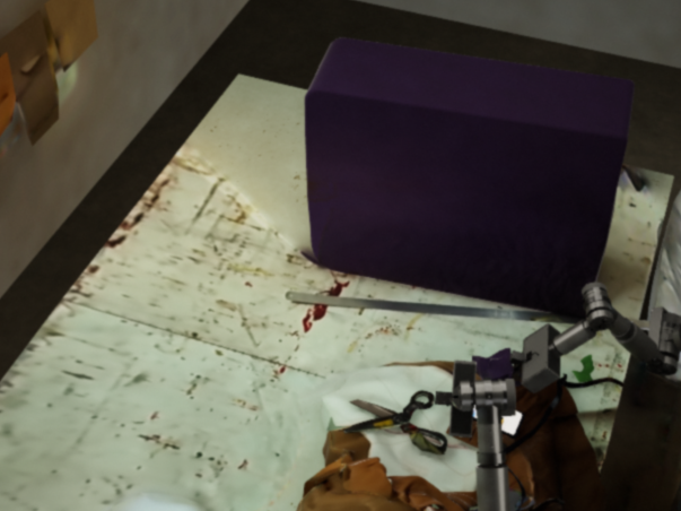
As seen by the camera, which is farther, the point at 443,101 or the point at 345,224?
the point at 345,224

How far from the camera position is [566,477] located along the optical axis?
8.729 feet

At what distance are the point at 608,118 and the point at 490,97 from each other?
28.9cm

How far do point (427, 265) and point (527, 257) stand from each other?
0.961ft

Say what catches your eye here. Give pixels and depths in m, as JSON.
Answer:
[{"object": "metal ruler", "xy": [468, 311], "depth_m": 3.055}, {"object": "purple block", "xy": [477, 191], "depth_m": 2.810}, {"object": "black scissors", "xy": [387, 416], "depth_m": 2.690}]

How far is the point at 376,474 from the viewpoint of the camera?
2463 millimetres

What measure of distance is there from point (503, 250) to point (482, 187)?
0.229 metres

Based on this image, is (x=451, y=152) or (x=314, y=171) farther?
(x=314, y=171)

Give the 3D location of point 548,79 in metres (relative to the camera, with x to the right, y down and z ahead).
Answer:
(0.526, -0.445, 2.725)

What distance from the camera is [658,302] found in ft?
12.980

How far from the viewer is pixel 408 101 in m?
2.669

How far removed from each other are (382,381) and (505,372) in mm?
360

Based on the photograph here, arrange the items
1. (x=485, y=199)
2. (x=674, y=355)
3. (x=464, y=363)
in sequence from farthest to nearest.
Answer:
(x=485, y=199) > (x=674, y=355) > (x=464, y=363)

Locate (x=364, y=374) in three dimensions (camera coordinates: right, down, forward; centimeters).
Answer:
(6.3, 31.6, 286.1)

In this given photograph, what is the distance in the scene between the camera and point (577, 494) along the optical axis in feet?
8.638

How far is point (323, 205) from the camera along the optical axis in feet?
9.847

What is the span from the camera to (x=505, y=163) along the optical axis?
2702mm

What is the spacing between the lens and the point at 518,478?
102.41 inches
